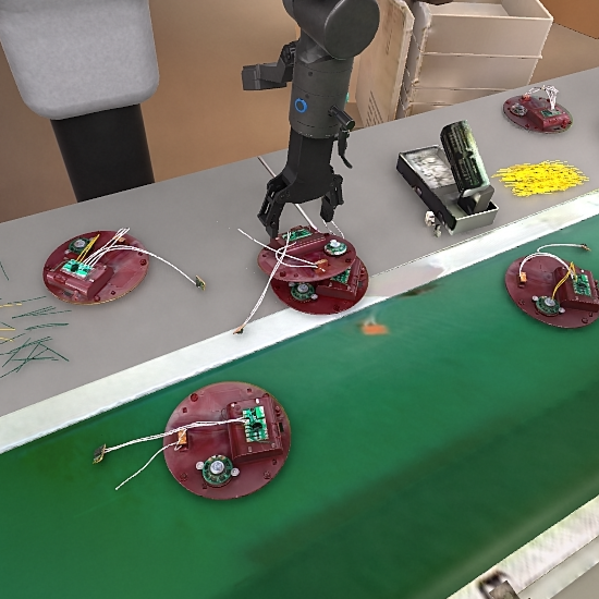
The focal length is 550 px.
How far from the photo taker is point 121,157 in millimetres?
821

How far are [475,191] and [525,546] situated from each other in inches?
17.68

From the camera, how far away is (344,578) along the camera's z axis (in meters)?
0.479

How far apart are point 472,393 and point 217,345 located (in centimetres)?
29.0

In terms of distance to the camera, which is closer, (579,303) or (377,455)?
(377,455)

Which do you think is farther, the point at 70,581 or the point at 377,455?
the point at 377,455

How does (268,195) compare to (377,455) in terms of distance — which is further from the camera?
(268,195)

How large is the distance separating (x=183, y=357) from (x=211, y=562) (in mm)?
216

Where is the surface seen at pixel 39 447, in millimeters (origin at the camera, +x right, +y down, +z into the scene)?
(-252, 143, 545)

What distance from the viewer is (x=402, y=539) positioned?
50.1 cm

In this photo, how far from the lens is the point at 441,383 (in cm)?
61.0

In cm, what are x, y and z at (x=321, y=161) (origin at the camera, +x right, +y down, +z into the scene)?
(2.5, -15.5, 61.1)

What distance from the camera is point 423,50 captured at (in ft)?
5.612

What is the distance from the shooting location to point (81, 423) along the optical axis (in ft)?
1.846

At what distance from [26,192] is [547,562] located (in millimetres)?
1907

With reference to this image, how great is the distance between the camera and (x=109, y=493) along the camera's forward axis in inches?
20.40

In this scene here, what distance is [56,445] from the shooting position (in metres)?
0.546

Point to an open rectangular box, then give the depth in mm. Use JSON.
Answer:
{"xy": [462, 207], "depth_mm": 787}
